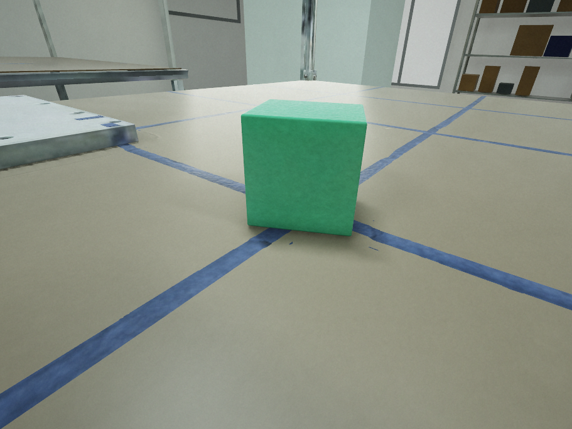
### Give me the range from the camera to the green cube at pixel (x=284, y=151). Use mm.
Approx. 122 millimeters

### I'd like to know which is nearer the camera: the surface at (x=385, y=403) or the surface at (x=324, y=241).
The surface at (x=385, y=403)

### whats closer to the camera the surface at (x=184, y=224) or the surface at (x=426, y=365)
The surface at (x=426, y=365)

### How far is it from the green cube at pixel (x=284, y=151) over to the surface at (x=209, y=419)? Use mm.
Approx. 92 millimeters

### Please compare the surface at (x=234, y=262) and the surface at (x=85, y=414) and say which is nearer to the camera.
The surface at (x=85, y=414)

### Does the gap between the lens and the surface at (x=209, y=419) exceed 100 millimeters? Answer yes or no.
No

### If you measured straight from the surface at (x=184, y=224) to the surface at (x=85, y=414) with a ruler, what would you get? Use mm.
Approx. 86 millimeters

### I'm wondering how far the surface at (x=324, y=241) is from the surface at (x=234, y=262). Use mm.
Approx. 41 millimeters

